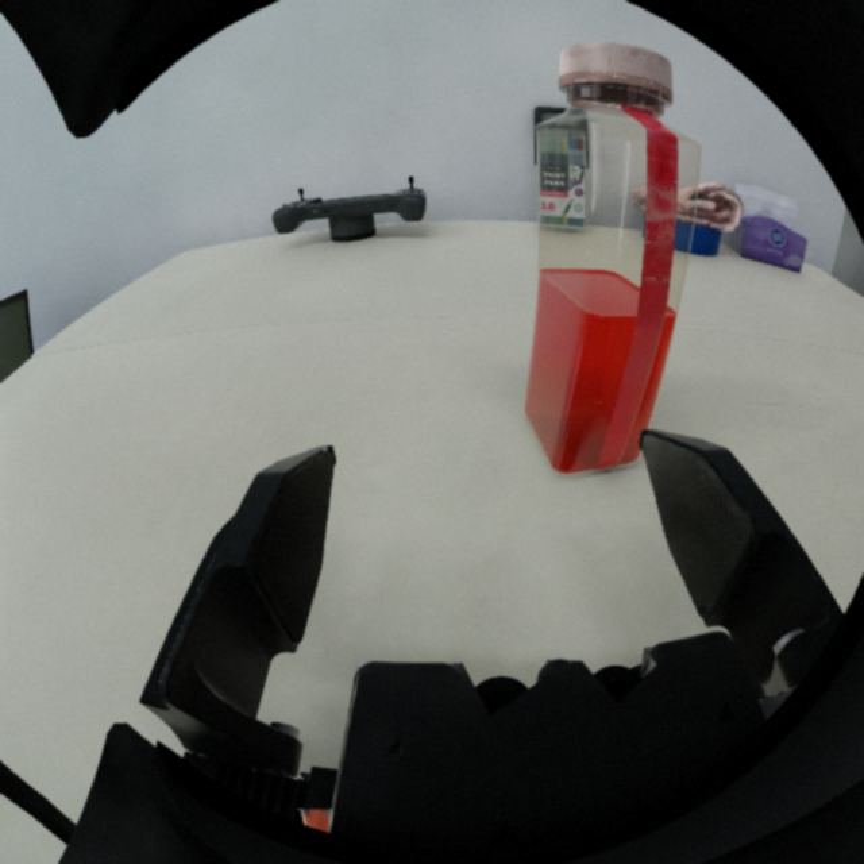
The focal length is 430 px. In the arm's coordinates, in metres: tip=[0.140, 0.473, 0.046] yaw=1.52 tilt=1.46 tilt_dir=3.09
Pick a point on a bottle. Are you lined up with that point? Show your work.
Bottle: pixel (593, 195)
Going straight down, the gripper lands at: (487, 565)
Gap right in the image ≈ 0.033 m
Gap up in the image ≈ 0.044 m
Image right, in the arm's axes = (cos(yaw), sin(yaw)) = (cos(1.52), sin(1.52)) = (0.051, 0.999)
Image up, in the arm's axes = (-sin(yaw), cos(yaw)) = (-0.999, 0.051)
Move = gap right * image right + gap up * image up = 0.033 * (0.051, 0.999) + 0.044 * (-0.999, 0.051) = (-0.042, 0.035) m
Target = tip + move = (0.140, 0.473) + (-0.042, 0.035) = (0.098, 0.508) m
Length of the move = sqrt((-0.042)^2 + 0.035^2) = 0.055 m
Lined up (within 0.02 m)? 0.055 >= 0.02, so no
